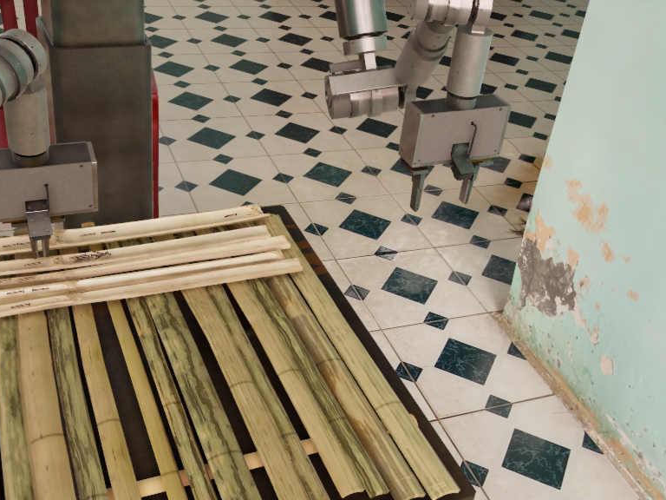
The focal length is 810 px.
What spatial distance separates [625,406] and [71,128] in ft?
3.906

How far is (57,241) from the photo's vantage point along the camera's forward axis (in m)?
1.158

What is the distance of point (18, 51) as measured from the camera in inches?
34.00

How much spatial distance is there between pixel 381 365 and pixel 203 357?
23.3 centimetres

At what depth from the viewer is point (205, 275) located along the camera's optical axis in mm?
1130

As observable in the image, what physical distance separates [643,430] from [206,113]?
1831 mm

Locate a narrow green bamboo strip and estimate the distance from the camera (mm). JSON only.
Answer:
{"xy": [156, 434], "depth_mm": 893}

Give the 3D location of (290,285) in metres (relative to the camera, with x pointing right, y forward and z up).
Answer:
(-0.061, 1.150, -0.050)

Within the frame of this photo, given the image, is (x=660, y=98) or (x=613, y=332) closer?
(x=660, y=98)

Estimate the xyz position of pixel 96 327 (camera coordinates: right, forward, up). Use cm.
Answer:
(-31.0, 106.0, -10.2)

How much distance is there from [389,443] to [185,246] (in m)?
0.453

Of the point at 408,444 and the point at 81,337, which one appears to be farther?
the point at 81,337

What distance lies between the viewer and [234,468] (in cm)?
85.9

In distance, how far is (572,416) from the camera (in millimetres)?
1757

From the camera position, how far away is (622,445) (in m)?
1.659

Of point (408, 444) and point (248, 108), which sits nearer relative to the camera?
point (408, 444)

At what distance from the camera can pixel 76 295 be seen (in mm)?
1060

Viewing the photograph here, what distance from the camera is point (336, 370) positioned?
1.009m

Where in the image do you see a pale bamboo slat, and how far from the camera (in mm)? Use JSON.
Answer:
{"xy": [176, 247], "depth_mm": 1185}
